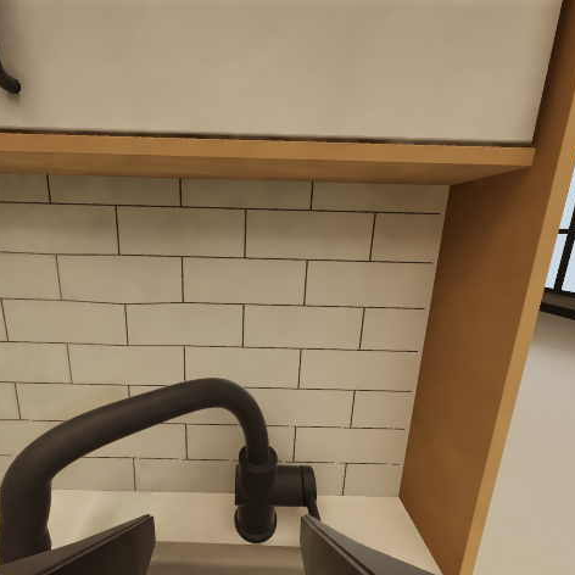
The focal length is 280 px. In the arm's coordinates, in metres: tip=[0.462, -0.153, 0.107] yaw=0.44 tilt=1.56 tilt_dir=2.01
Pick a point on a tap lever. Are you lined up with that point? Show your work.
Tap lever: pixel (311, 498)
Going straight down, the gripper lands: below the picture
Gap right in the picture ≈ 0.059 m
Gap up in the picture ≈ 0.103 m
Picture right, in the arm's axes = (cos(yaw), sin(yaw)) = (cos(0.44), sin(0.44)) = (0.905, 0.426)
Picture up, in the arm's axes = (-sin(yaw), cos(yaw)) = (-0.426, 0.905)
Move = gap right × picture right + gap up × picture up = 0.059 × (0.905, 0.426) + 0.103 × (-0.426, 0.905) = (0.010, 0.118) m
Target = tip + move = (0.462, -0.153) + (0.010, 0.118) = (0.472, -0.035) m
Length of the move = √(0.010² + 0.118²) = 0.118 m
Lined up (within 0.02 m)? 0.118 ≥ 0.02, so no
